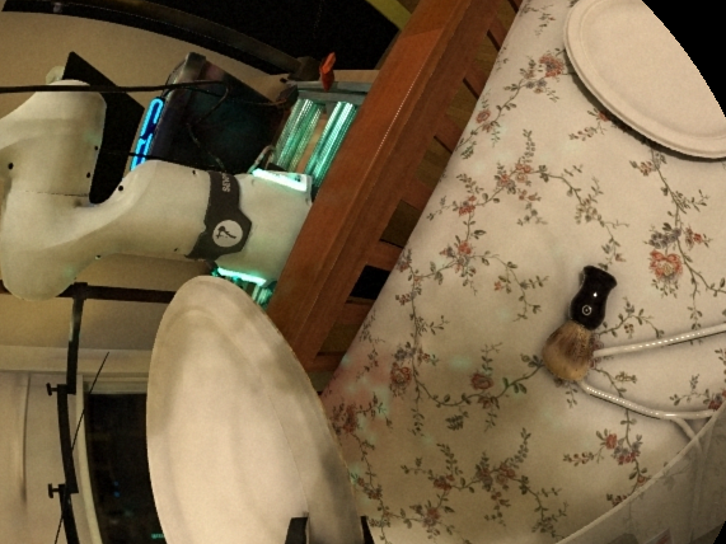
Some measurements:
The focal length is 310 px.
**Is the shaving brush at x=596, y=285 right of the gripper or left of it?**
Should be right.

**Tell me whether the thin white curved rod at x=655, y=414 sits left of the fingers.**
no

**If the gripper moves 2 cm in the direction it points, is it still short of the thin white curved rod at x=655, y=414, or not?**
yes

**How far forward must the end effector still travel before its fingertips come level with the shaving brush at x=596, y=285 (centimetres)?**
Looks like 7 cm.

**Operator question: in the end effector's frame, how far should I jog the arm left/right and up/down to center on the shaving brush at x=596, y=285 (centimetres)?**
Shift 23 cm to the right and 13 cm up.

